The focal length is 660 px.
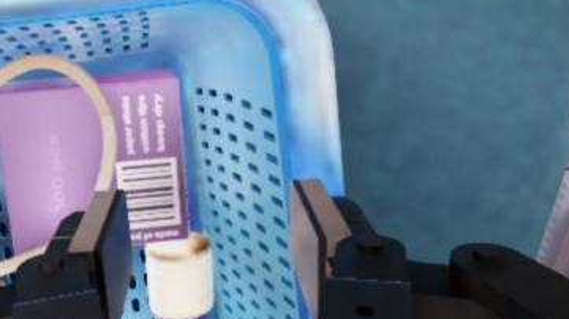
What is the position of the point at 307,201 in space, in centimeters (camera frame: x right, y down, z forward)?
(0.5, 0.9, 14.2)

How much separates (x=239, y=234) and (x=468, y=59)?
0.144m

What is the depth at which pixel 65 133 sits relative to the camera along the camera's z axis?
239mm

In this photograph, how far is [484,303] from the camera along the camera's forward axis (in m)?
0.107

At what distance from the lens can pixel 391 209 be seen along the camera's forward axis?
13.18 inches

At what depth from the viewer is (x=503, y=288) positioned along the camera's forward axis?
10.4cm

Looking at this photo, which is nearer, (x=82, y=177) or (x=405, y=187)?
(x=82, y=177)

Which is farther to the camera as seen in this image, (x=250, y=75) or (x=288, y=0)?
(x=250, y=75)

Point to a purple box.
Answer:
(67, 150)

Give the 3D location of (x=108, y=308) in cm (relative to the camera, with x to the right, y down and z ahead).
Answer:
(-3.4, 2.9, 12.4)

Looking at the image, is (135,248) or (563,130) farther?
(563,130)

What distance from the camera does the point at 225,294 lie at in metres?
0.300

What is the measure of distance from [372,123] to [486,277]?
218mm

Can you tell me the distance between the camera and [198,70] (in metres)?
0.271

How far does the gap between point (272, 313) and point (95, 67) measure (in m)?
0.127

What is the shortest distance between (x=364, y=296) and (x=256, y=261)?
0.542 ft

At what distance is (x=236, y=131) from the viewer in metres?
0.245

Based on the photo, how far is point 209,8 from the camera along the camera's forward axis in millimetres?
208
